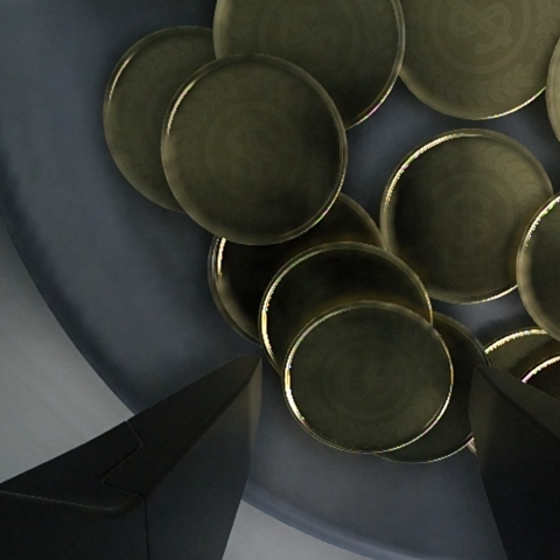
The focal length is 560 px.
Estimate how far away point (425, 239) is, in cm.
10.8
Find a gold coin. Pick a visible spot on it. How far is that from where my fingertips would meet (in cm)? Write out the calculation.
Where the fingertips would meet: pixel (366, 387), depth ≈ 10.9 cm
Gold coin: pixel (343, 392), depth ≈ 11.1 cm
Ahead = object depth - fingertip depth = 11.1 - 10.9 = 0.2 cm
Right of the fingertips ≈ -0.5 cm
Down from the fingertips ≈ 0.1 cm
Straight-line distance = sqrt(ahead^2 + right^2 + down^2) = sqrt(0.2^2 + (-0.5)^2 + 0.1^2) = 0.5 cm
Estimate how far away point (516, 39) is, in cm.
10.0
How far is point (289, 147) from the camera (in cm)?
10.1
